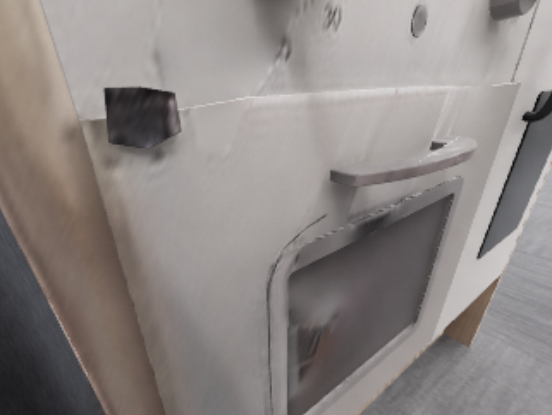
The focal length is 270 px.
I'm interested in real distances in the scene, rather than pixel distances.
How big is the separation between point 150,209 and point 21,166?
0.035 metres

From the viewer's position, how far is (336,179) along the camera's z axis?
13.8 centimetres

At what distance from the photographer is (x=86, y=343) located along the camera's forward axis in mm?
84

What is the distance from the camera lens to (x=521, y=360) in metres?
0.598

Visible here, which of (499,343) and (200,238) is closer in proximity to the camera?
(200,238)

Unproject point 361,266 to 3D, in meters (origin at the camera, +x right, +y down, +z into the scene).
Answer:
(0.057, 0.044, 0.196)

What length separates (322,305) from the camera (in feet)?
0.583

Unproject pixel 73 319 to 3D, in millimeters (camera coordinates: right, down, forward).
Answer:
(-70, 39, 79)

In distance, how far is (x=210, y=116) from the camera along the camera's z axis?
0.302 ft

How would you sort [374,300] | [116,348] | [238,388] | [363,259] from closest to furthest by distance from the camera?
[116,348] → [238,388] → [363,259] → [374,300]

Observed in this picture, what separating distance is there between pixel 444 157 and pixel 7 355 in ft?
1.260

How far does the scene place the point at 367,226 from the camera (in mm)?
177

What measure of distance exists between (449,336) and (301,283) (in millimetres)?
678

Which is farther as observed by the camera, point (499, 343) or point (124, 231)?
point (499, 343)

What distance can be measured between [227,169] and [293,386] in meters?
0.169

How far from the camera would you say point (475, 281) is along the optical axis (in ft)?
1.440

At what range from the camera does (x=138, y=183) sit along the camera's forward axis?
0.266 ft
